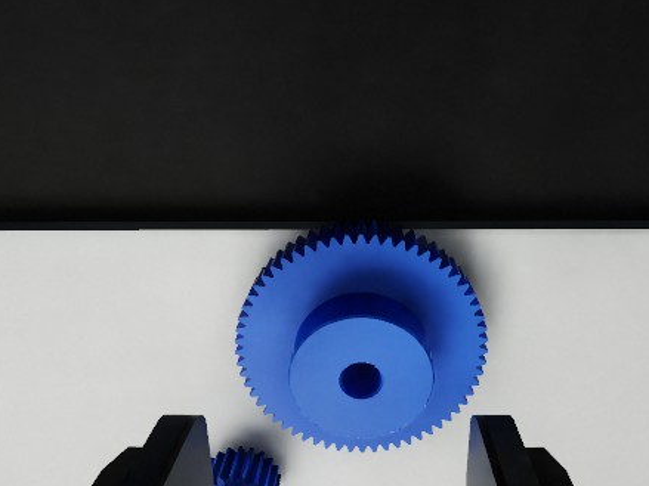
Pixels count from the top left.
Prompt: hmm, the surface at <603, 426>... left of my hand or right?
Response: Right.

Prompt: Sideways, where's the surface at <80, 206> compared to the fingertips?
Response: Left: 6.8 cm.

Prompt: up or down in the picture so the gripper points at the surface at <80, 206>
Response: Up.

Prompt: Given the gripper's current pointing direction, how far ahead of the fingertips is the surface at <80, 206>?
Response: 4.8 cm.

